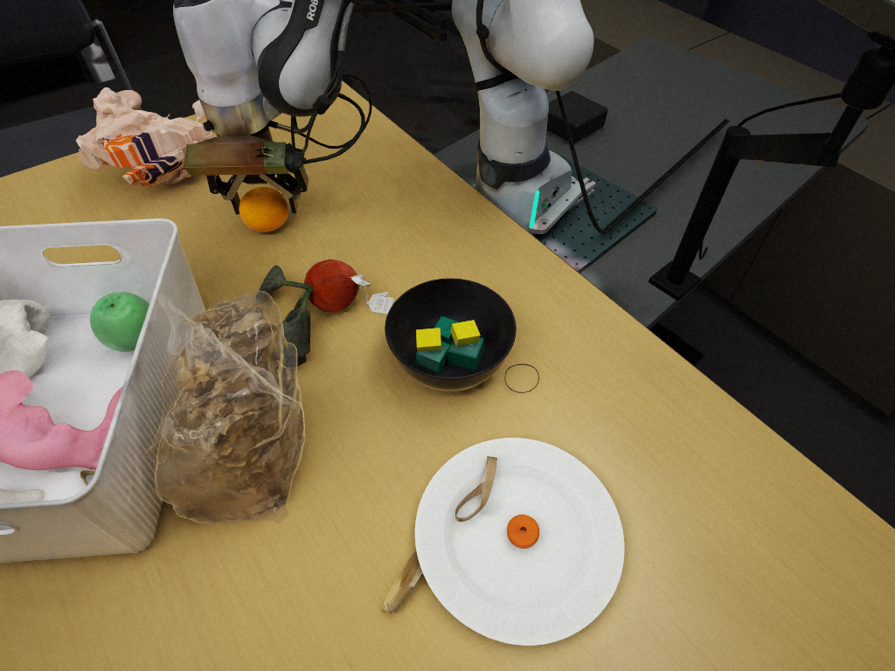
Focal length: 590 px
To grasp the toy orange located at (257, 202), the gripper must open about seventy-five millimetres.
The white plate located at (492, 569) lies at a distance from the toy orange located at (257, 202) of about six hundred fifty-four millimetres.
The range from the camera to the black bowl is eight hundred twenty-three millimetres.
